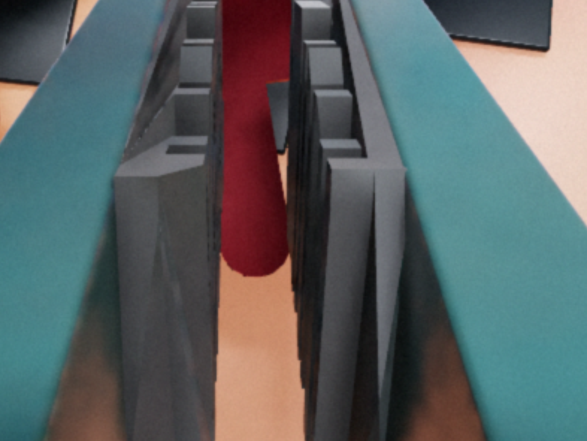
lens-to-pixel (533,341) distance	2.8 cm.
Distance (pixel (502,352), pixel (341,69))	2.5 cm.
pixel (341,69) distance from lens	4.9 cm.
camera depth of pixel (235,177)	8.8 cm.
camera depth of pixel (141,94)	4.4 cm.
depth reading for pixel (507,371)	2.7 cm.
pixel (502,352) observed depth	2.8 cm.
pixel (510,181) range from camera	3.7 cm.
